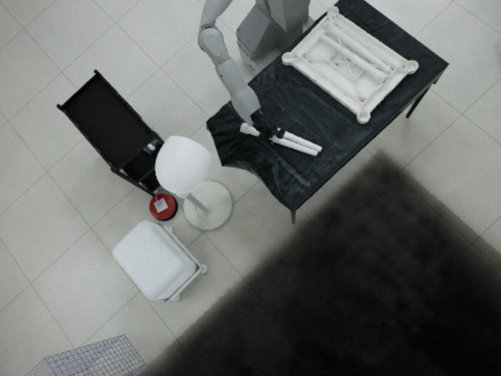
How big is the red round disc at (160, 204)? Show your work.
Actual size ≈ 20.4 cm
Edges: (152, 197), (174, 216)
Size in pixels = √((174 − 152)² + (216 − 197)²) = 29 px
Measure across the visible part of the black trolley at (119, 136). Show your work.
Actual size ≈ 32.5 cm
Edges: (100, 155), (141, 117)
Size in pixels = √((141 − 100)² + (155 − 117)²) = 56 px
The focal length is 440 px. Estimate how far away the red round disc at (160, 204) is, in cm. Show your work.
Depth = focal length × actual size ÷ size in pixels = 440 × 20.4 ÷ 29 = 309.5 cm
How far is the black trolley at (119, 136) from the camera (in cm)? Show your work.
Depth = focal length × actual size ÷ size in pixels = 440 × 32.5 ÷ 56 = 255.4 cm
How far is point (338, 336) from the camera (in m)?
2.728
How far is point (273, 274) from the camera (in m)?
2.894
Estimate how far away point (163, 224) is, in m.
3.125
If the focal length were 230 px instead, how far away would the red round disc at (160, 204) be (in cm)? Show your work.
Depth = focal length × actual size ÷ size in pixels = 230 × 20.4 ÷ 29 = 161.8 cm
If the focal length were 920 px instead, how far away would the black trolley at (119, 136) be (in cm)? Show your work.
Depth = focal length × actual size ÷ size in pixels = 920 × 32.5 ÷ 56 = 533.9 cm
